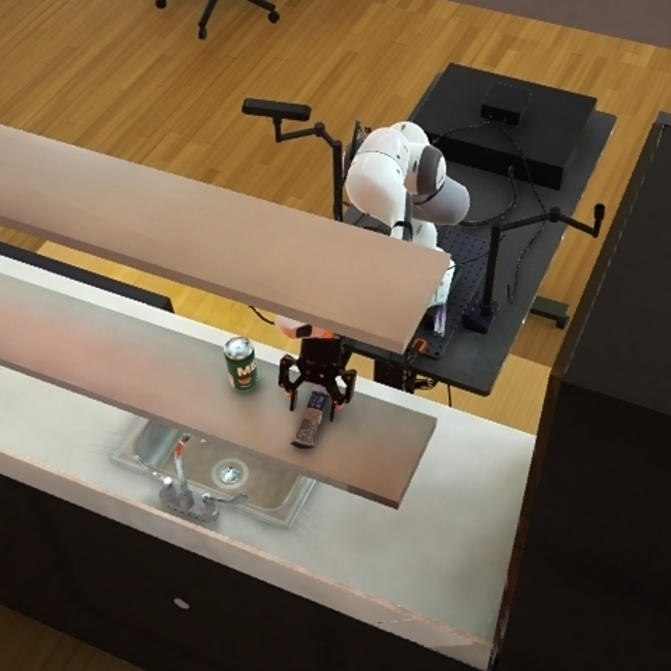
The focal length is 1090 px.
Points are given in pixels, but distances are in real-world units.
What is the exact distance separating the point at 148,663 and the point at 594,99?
2131mm

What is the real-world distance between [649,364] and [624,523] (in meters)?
0.293

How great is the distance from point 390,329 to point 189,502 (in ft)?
3.368

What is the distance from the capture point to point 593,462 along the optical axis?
1.615 metres

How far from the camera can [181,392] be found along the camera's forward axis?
82.73 inches

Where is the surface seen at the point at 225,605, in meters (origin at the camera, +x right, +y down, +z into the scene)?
(-0.260, 0.641, 2.576)

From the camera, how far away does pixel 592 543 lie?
176.3 cm

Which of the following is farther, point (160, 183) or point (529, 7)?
point (160, 183)

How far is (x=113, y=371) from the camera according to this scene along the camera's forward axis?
7.021 ft

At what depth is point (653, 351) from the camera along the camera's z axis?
155.1 cm

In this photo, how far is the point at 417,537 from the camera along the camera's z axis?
2459 millimetres

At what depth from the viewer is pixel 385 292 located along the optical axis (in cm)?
167.2

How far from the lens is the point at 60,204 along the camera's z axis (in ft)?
5.983

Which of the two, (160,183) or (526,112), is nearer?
(160,183)

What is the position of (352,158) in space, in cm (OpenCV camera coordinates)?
(3.6, -36.6, 226.3)

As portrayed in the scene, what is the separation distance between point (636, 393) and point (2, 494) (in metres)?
1.733

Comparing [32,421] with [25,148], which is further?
[32,421]
